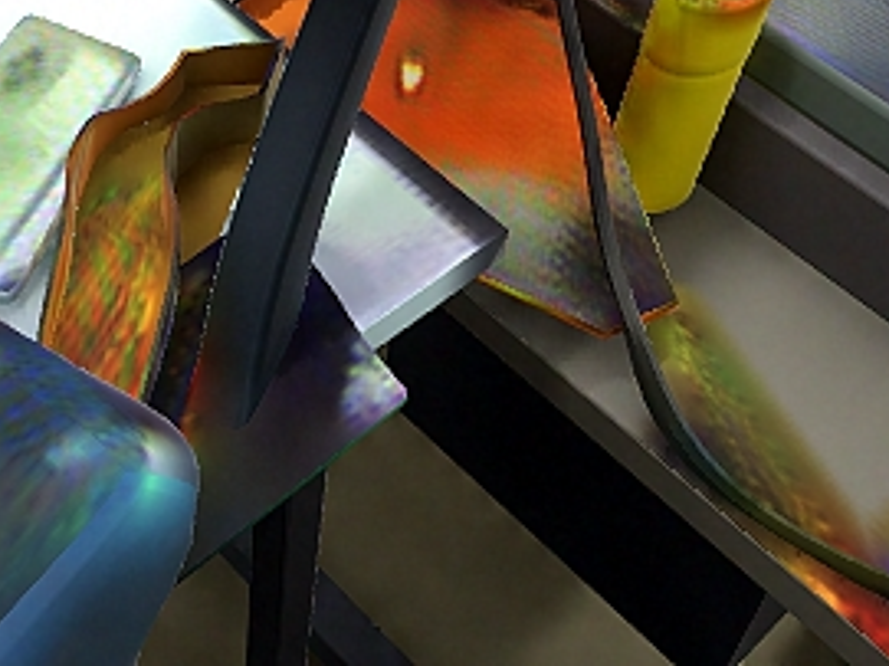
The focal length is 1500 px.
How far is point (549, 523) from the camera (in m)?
1.296
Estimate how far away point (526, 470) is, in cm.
128.3
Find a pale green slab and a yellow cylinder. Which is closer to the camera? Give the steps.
Pale green slab: pixel (4, 205), depth ≈ 80.0 cm
Yellow cylinder: pixel (700, 11), depth ≈ 89.8 cm
Comparison: 80.0 < 89.8
Closer: pale green slab
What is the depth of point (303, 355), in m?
0.764
